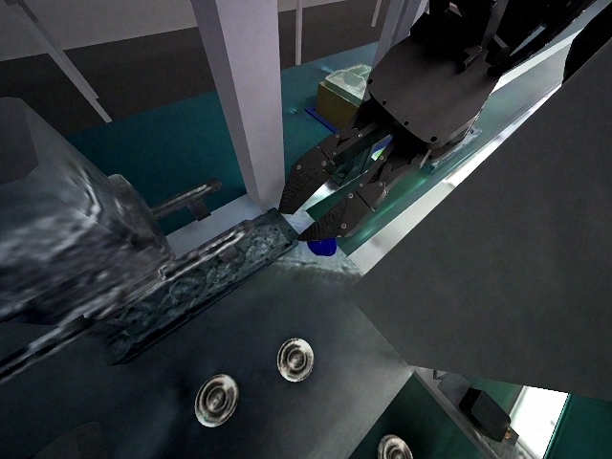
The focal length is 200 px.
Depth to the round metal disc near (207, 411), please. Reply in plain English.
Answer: Maybe 0.169m.
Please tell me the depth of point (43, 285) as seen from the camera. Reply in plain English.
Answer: I'd say 0.111m.
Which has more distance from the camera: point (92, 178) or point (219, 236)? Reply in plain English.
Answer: Point (219, 236) is the more distant one.
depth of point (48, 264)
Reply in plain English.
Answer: Looks like 0.105m.
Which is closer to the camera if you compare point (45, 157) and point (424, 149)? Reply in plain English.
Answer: Point (45, 157) is closer.
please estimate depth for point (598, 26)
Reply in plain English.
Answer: Estimated at 0.099m.
